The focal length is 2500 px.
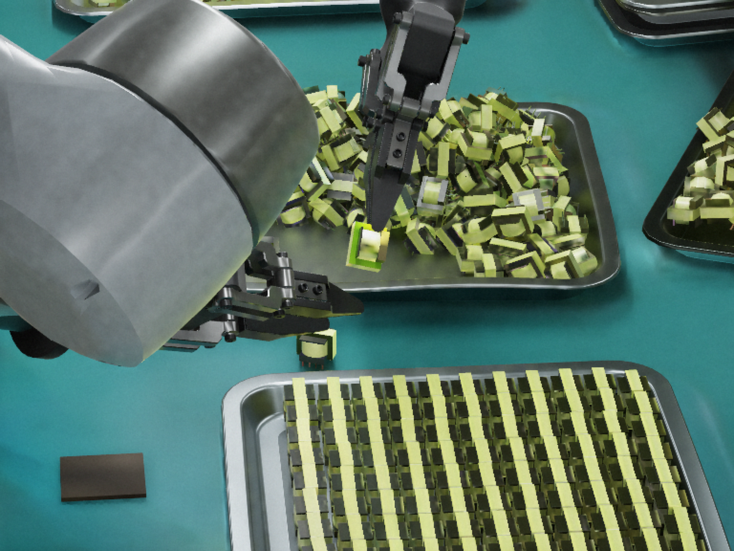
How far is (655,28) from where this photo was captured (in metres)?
2.06

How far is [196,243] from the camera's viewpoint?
2.704ft

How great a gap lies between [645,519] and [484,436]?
12.3cm

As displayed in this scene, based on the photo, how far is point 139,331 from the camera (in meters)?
0.82

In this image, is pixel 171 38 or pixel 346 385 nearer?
pixel 171 38

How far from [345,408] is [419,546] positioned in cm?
14.7

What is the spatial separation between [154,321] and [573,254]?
0.89 meters

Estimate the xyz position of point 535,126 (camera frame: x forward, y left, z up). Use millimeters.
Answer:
(1841, -124, 109)

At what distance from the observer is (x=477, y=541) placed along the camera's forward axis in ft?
4.66

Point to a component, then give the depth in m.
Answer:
(361, 249), 1.388 m

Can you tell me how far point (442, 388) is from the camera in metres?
1.55

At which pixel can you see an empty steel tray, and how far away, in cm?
(716, 11), 201.5 cm

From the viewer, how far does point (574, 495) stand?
4.758 ft

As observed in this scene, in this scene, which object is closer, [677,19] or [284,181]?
[284,181]

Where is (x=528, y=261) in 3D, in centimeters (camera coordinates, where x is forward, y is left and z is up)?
(167.0, -10.8, 0.9)

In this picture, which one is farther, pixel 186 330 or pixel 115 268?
pixel 186 330

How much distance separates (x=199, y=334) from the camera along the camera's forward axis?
132.7 cm

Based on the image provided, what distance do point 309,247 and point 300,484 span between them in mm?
314

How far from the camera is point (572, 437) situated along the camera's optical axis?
1507 mm
